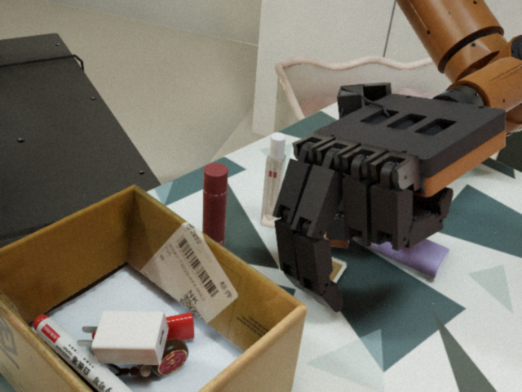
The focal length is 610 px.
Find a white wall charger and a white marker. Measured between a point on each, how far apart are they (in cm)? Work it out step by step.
White wall charger: pixel (143, 344), depth ≈ 43.9 cm
White marker: pixel (102, 373), depth ≈ 44.8 cm
Gap across the image ≈ 4.0 cm
Depth gap = 44.8 − 43.9 = 0.9 cm
Straight-line distance = √(gap across the image² + depth gap²) = √(4.0² + 0.9²) = 4.1 cm
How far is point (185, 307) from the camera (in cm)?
53.3
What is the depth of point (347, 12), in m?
1.452
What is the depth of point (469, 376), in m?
0.517
